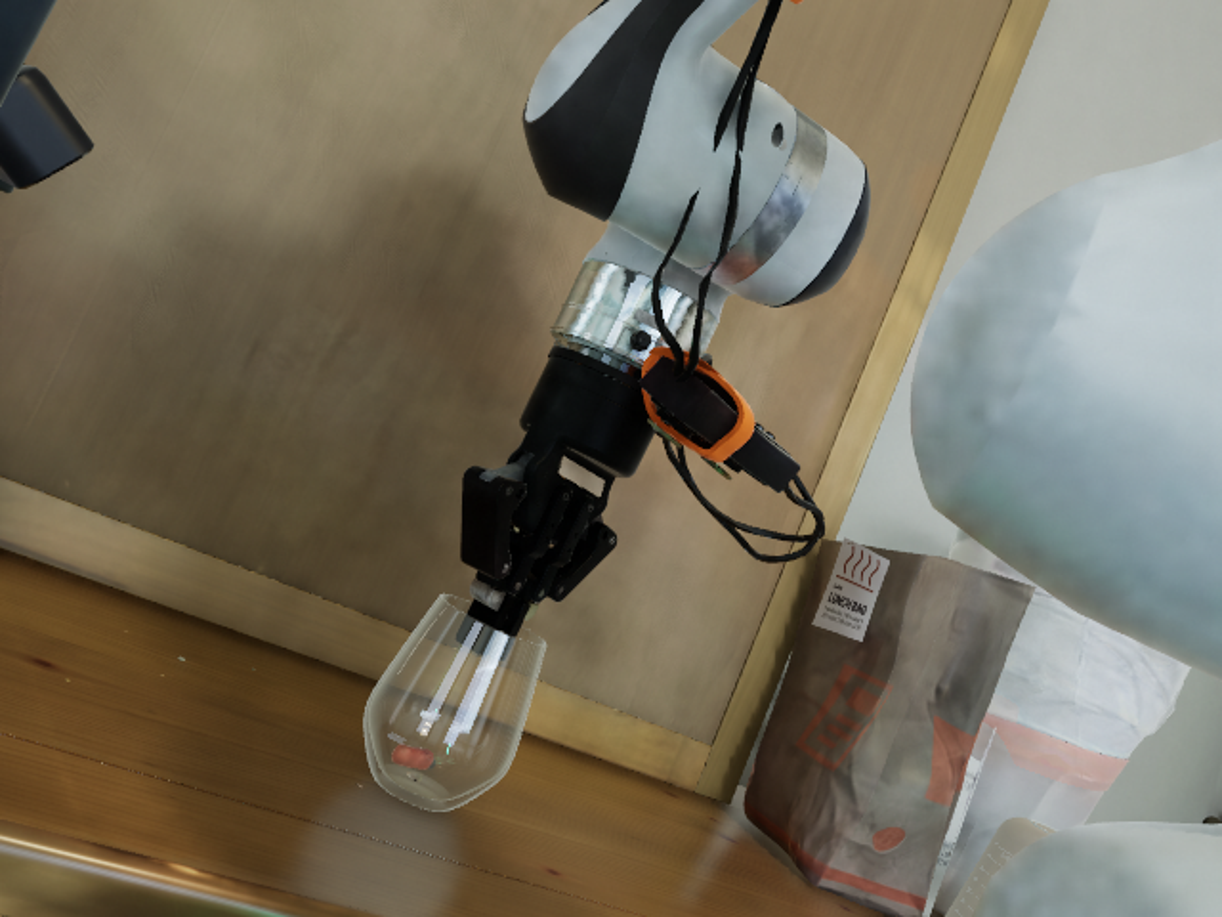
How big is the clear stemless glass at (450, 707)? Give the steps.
Physical span ≈ 10.8 cm
Edge pixels: (404, 801), (492, 626)
Span in pixels = sqrt((492 - 404)^2 + (801 - 626)^2) = 196 px
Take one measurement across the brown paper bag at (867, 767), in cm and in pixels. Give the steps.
Physical span ≈ 27.8 cm
Edge pixels: (830, 891), (932, 556)
Span in pixels = sqrt((932 - 830)^2 + (891 - 556)^2) = 350 px
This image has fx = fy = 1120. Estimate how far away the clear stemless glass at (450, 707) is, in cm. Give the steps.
Depth = focal length * physical span / span in pixels = 1120 * 10.8 / 196 = 61.7 cm
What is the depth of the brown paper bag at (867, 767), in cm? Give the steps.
Depth = focal length * physical span / span in pixels = 1120 * 27.8 / 350 = 89.0 cm
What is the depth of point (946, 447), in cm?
26.8
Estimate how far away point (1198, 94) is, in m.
1.29
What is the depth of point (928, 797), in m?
0.87
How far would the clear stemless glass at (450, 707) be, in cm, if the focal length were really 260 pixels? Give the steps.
Depth = focal length * physical span / span in pixels = 260 * 10.8 / 196 = 14.3 cm
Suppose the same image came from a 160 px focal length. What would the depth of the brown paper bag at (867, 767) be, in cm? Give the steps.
Depth = focal length * physical span / span in pixels = 160 * 27.8 / 350 = 12.7 cm
